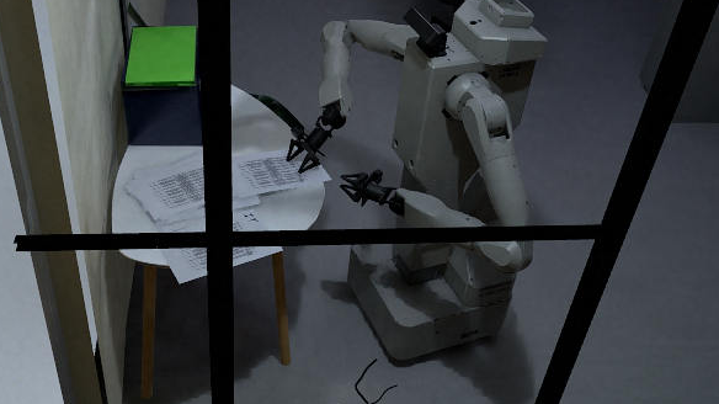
- need distance the printed sheet near (169,187) to the green folder near (154,54)
- 1.6 feet.
- What's the depth to point (435,217)?
- 8.5 feet.
- How far is the printed sheet near (169,187) from me, looking through this camera?
- 8.7 feet.
